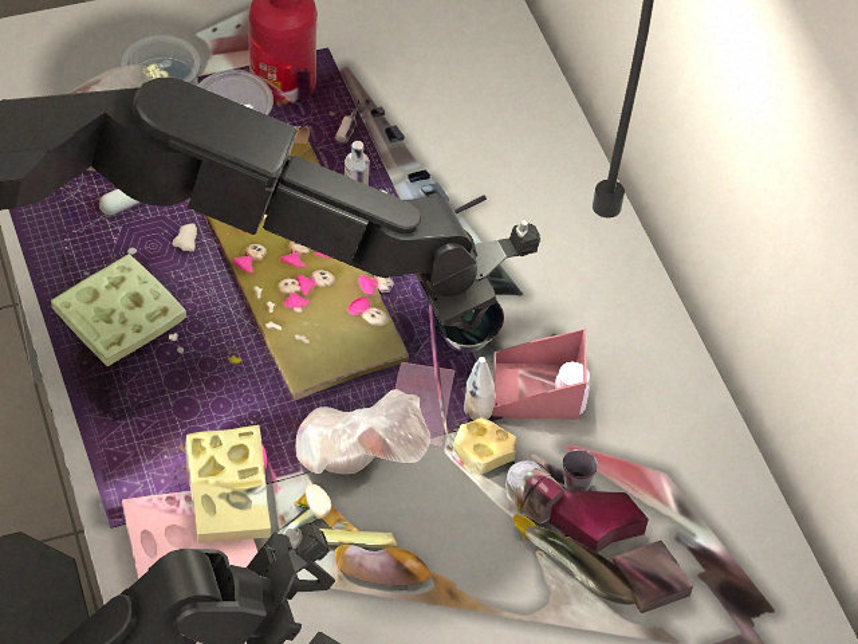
Input: Tell me how wide the yellow silicone block mold at 221,487 is. In centimeters, please. Digits only.
Output: 8
Input: Which one's further back, the red container at 286,46 or the mauve-brown square box at 653,578?
Output: red container
Input: Hey, how wide's the pale green silicone mold at 118,317 (centimeters)? Digits only.
Output: 12
Input: Estimate the distance between the camera and the olive board at 310,370. In centimeters, please. Digits only.
Output: 224
